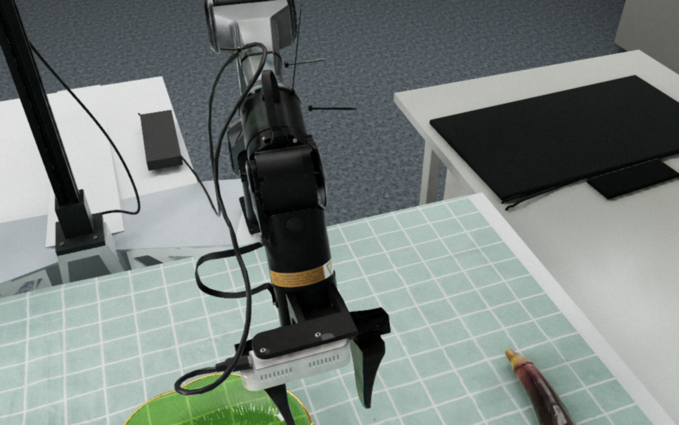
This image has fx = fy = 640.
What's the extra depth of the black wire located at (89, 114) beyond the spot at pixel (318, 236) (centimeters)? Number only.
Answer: 43.8
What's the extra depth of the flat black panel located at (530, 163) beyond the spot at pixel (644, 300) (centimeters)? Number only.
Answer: 25.1
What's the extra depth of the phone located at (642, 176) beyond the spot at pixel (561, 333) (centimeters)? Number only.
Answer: 30.6
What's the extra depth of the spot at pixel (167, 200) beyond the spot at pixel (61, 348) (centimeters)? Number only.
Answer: 29.2
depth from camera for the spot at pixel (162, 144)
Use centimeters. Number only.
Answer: 127.4
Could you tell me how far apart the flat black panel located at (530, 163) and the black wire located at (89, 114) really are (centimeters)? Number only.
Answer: 77.4
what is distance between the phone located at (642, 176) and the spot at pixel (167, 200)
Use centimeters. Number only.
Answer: 86.4
